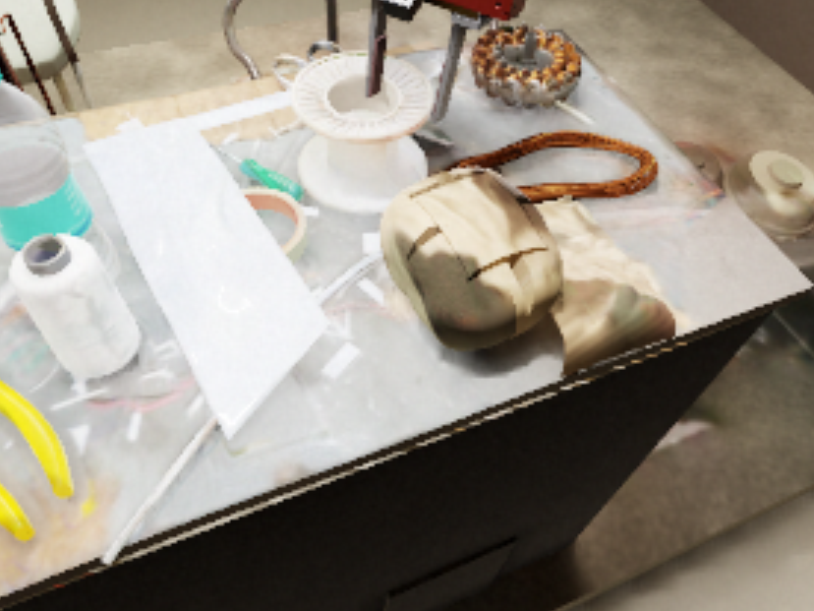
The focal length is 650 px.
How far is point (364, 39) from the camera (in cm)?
238.9
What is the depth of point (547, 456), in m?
0.743
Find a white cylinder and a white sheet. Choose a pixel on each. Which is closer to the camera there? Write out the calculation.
White cylinder: pixel (72, 293), depth ~ 44.5 cm
White sheet: pixel (166, 172), depth ~ 64.1 cm
Compare the depths: 44.5 < 64.1
Closer: white cylinder
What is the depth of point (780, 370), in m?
1.630
